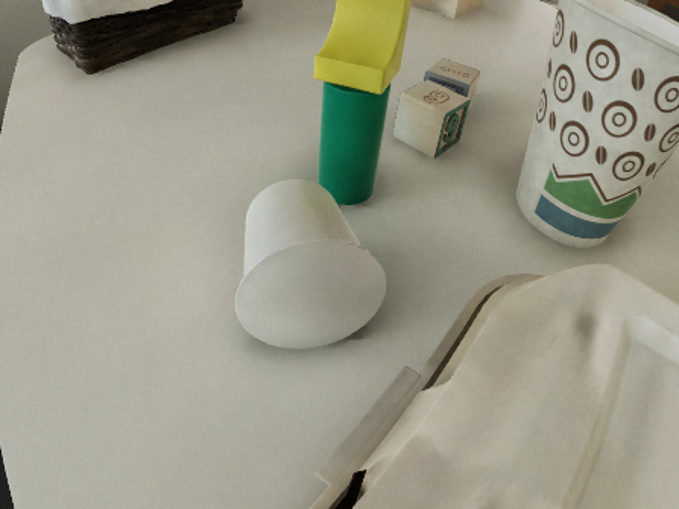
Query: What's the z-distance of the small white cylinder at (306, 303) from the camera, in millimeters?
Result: It's about 137 mm away.
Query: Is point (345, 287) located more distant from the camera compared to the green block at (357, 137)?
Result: no
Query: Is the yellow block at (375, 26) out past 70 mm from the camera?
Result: yes
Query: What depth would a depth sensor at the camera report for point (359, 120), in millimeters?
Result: The depth is 169 mm.
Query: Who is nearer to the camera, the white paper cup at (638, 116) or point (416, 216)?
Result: The nearer one is the white paper cup at (638, 116).
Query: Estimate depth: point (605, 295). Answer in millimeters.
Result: Looks like 76 mm.
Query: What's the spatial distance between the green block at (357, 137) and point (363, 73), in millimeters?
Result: Looks like 29 mm.
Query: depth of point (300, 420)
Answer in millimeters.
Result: The depth is 135 mm.
